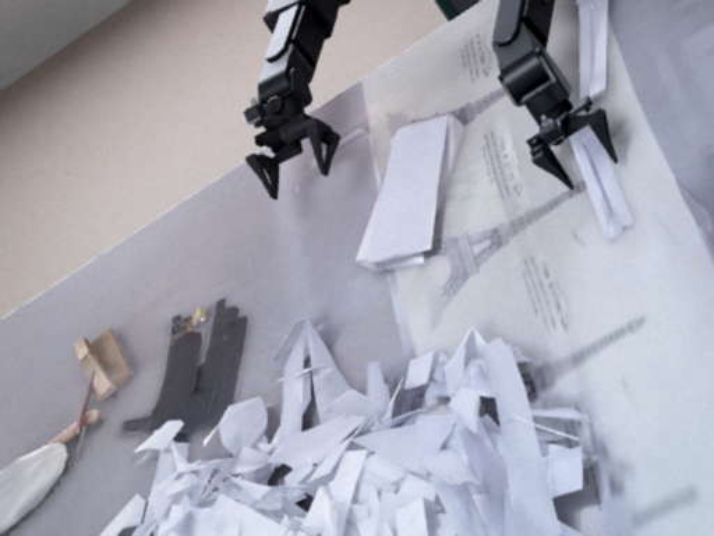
[request] From the camera's point of view, is pixel (396, 41) or the dark grey cutout at (218, 365) farther away? Tell me briefly.
[reply] The more distant is pixel (396, 41).
[request] What's the depth of the folded white paper at (396, 221) in this frame? (in m) Tell me briefly.
[reply] Depth: 2.60 meters.
[request] How far does the white paper scrap at (320, 436) lie from the point of view of this shot? (in m) Tell me briefly.
[reply] Looks like 2.45 meters.
[request] How far does the camera sit from pixel (304, 388)? (in m) Tell me briefly.
[reply] It's 2.55 meters away.
[request] I want to know how far pixel (27, 476) is from the camera. (in m) Tell me briefly.
[reply] Approximately 2.81 meters.
[request] Who's farther from the camera here, pixel (433, 448) or pixel (282, 124)? Tell me briefly.
[reply] Pixel (282, 124) is the farther one.
